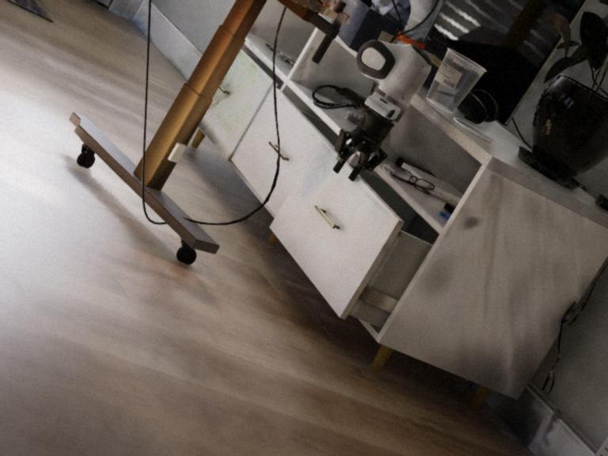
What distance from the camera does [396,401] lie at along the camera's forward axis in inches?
151.01

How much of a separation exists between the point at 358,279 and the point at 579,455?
708 mm

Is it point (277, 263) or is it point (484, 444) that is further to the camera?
point (277, 263)

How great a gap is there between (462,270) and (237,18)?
2.704 feet

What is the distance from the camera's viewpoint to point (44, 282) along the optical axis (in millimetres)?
3265

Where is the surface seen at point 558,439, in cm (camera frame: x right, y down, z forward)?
(63.2, 52.6, 402.6)

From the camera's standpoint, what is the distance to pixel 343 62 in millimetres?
4743

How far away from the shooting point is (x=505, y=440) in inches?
159.13

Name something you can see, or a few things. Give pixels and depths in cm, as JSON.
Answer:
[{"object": "plant saucer", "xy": [525, 156], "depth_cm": 399.6}, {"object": "clear cup", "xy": [455, 86], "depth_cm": 408.0}]

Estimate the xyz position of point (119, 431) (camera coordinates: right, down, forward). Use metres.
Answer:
(-0.316, 0.348, 2.770)

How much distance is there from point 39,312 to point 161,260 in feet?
2.567

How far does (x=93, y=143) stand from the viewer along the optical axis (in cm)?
418.7

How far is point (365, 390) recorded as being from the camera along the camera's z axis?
12.408 feet

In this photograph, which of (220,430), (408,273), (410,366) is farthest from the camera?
(410,366)

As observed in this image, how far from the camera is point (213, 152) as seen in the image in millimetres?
5330

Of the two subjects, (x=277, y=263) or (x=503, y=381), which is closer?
(x=503, y=381)

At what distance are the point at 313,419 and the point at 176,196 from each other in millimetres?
1277

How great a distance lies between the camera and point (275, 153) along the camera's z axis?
4.531m
